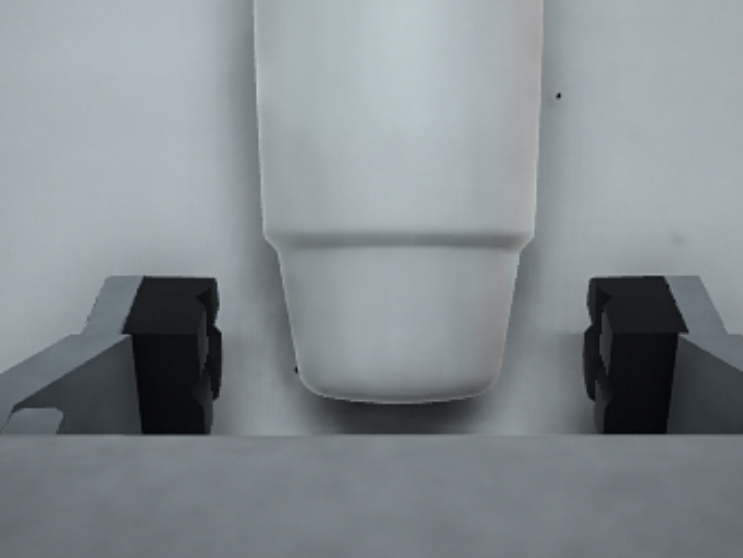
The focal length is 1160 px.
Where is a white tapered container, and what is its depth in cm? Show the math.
Pixel: (400, 183)
Edges: (258, 123), (538, 123)
Apparent size = 538 - 258 = 280 px
Actual size: about 3.9 cm
Distance from the camera = focal length * actual size / apparent size = 1160 * 3.9 / 280 = 16.2 cm
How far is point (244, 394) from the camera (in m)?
0.176
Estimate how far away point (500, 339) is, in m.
0.160
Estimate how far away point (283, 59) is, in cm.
15.6
